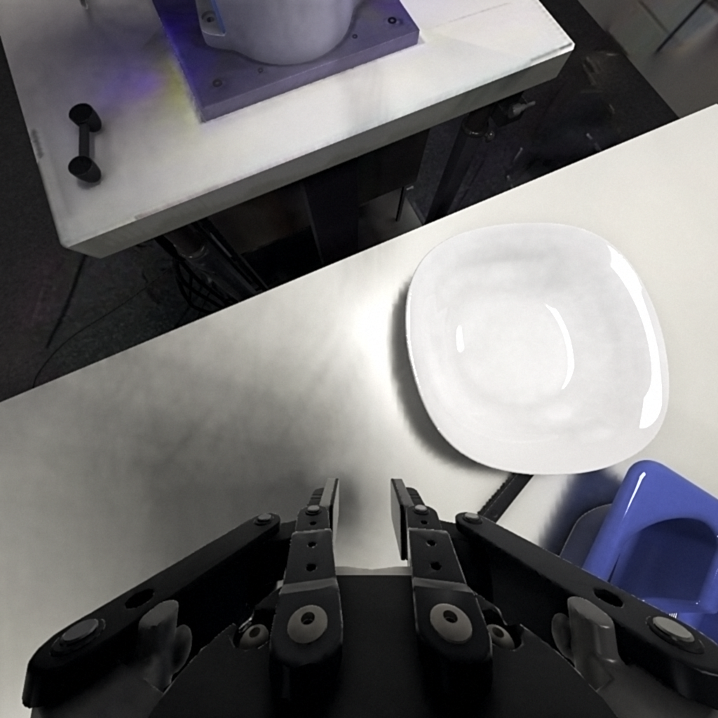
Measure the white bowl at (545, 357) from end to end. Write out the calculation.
Actual size ≈ 21.4 cm
Edge pixels: (515, 223), (557, 475)
Size in pixels = √((557 - 515)² + (475 - 223)²) = 255 px
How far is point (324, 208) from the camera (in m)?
0.41
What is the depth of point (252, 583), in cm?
8.1
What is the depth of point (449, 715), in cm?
3.5
